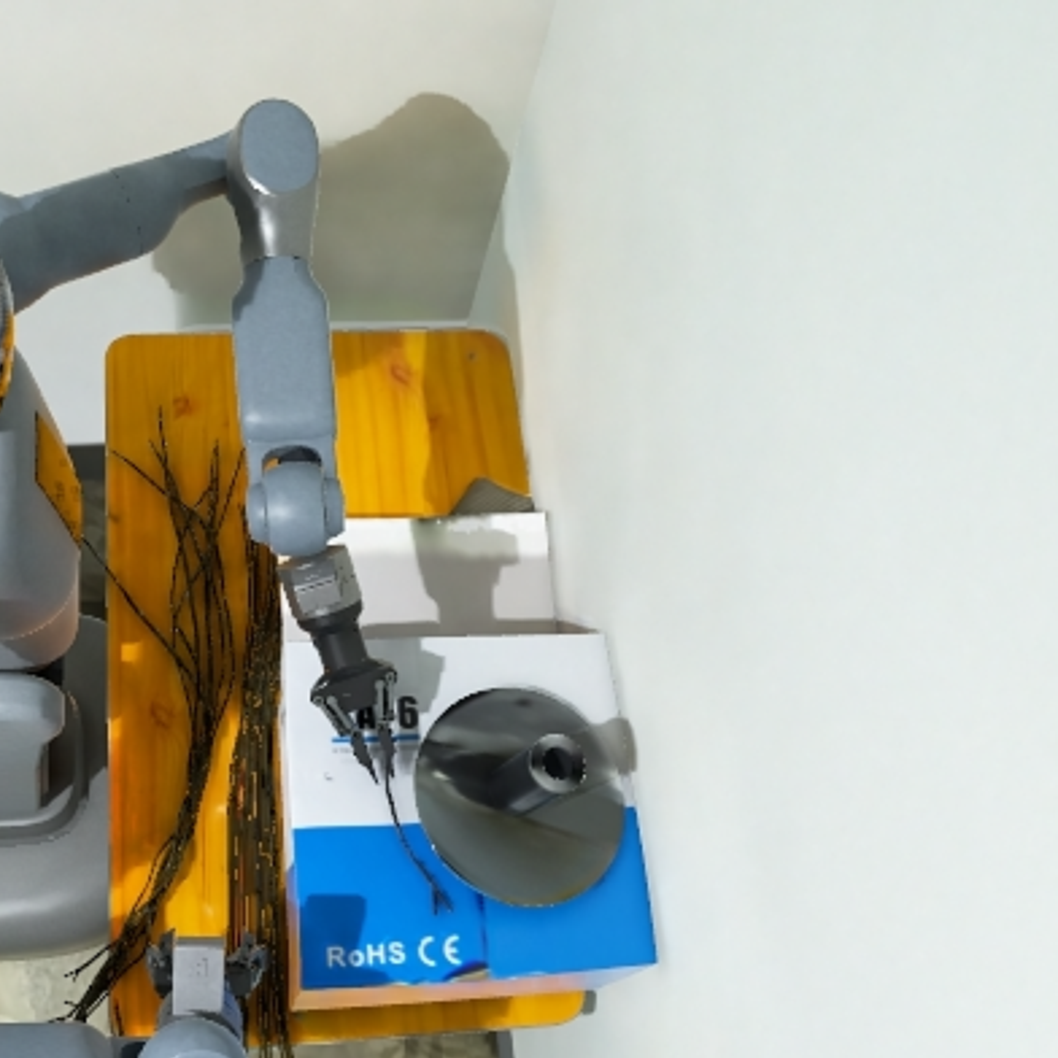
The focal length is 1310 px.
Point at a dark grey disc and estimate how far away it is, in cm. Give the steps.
Location: (522, 765)
Edge pixels: (439, 717), (598, 876)
Span in pixels = √((598 - 439)² + (876 - 717)²) = 225 px
Real span ≈ 23.3 cm
Distance = focal length · real span / span in pixels = 1310 · 23.3 / 225 = 135.7 cm
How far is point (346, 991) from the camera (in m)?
1.354
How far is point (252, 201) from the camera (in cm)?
128.2
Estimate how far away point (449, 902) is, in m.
1.357
